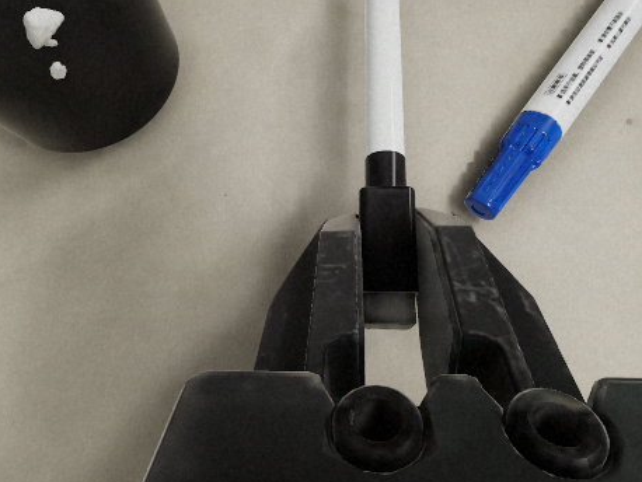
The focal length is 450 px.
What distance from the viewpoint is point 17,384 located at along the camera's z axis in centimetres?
12.4

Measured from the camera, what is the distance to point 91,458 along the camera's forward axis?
118 mm

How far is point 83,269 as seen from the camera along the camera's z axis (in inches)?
5.16

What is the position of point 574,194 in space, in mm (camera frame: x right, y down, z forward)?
(73, -14, 128)

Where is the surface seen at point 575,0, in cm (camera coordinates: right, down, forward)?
(8.5, -8.1, 14.5)

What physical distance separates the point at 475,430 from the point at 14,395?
0.446 ft

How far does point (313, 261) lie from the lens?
0.08 m

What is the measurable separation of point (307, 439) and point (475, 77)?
0.14 m

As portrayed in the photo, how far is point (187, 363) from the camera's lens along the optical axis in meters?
0.12

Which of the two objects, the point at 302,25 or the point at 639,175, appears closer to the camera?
the point at 639,175

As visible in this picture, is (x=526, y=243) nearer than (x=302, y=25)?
Yes

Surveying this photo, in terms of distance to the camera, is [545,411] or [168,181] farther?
[168,181]

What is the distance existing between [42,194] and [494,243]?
0.445ft

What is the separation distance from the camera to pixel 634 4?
0.417 ft

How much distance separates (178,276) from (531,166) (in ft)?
0.34

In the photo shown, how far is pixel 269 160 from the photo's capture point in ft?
0.45

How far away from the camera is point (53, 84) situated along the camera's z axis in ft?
0.35

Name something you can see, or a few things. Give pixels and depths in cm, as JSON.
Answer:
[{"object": "white marker", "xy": [397, 280], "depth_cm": 9.0}]
